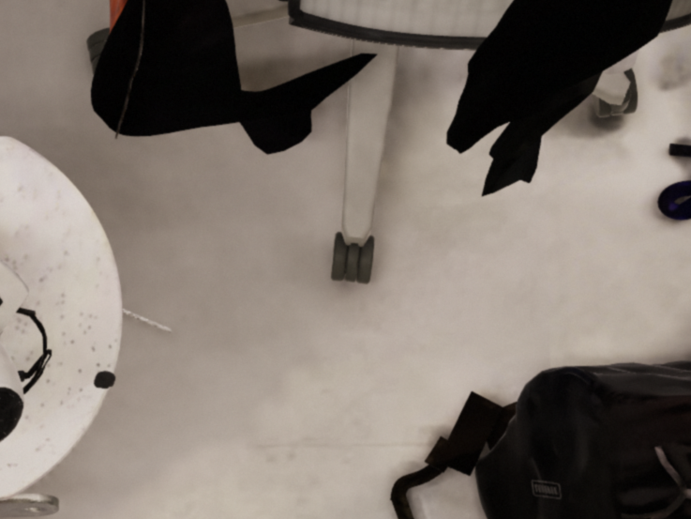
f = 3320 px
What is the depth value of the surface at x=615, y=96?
Roughly 13.2 feet

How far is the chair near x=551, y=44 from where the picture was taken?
Roughly 10.8 feet

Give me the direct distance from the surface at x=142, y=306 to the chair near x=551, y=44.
Roughly 2.9 feet

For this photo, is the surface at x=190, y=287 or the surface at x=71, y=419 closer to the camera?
The surface at x=71, y=419

